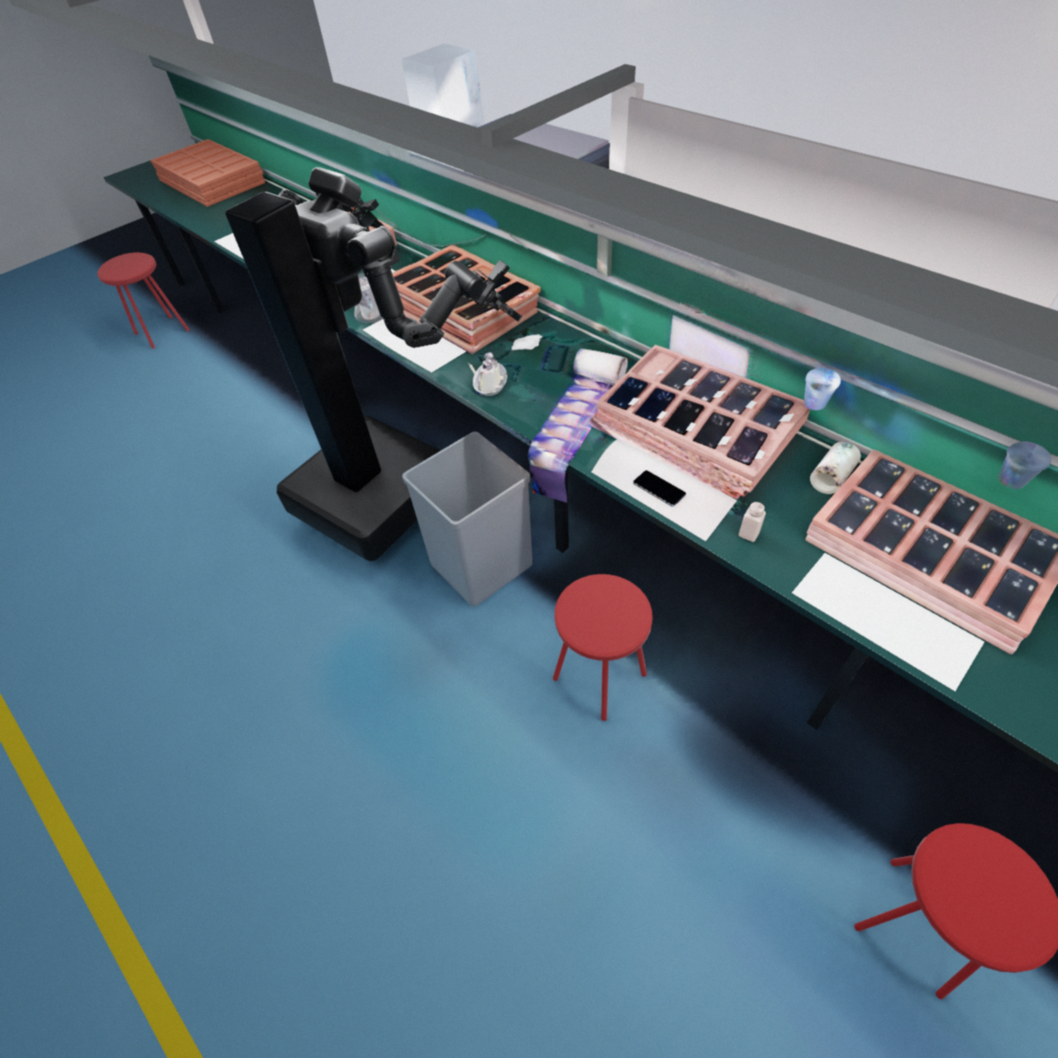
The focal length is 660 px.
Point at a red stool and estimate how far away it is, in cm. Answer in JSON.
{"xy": [588, 609], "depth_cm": 217.1}
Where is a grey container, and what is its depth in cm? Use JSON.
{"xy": [483, 499], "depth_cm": 289.9}
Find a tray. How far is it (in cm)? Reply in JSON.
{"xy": [933, 580], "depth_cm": 172.3}
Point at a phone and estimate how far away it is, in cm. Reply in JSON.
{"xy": [1029, 555], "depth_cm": 175.8}
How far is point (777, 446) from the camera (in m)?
2.035
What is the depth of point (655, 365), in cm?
234.4
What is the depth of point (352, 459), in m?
2.742
